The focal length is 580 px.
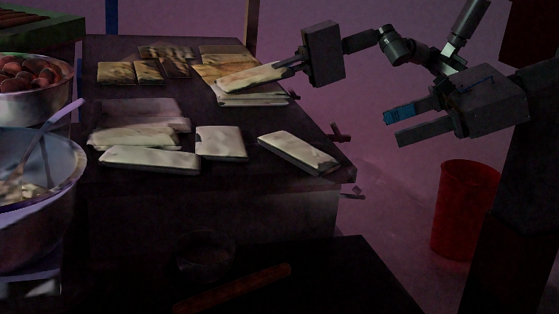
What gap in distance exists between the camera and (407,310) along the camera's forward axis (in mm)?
965

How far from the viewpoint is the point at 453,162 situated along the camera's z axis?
2.789 meters

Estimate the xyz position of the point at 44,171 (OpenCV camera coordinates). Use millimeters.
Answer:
(-319, 19, 783)

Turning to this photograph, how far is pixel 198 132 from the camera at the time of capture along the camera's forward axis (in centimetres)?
114.8

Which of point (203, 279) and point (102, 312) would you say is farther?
point (203, 279)

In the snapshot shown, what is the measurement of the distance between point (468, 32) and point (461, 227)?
1.332 metres

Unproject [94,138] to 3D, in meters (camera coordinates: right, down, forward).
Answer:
(-0.343, -0.034, 1.072)

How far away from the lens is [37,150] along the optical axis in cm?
77.7

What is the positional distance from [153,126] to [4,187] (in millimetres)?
453

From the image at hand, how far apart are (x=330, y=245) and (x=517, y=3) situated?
67.3 centimetres

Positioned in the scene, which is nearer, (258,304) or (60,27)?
(258,304)

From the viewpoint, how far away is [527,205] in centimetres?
131.5

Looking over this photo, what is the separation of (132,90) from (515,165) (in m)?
0.919

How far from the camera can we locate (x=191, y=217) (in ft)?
3.492

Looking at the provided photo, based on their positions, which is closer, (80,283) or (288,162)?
(80,283)

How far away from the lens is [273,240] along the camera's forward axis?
3.741 ft

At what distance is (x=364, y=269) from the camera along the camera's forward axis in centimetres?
106.0

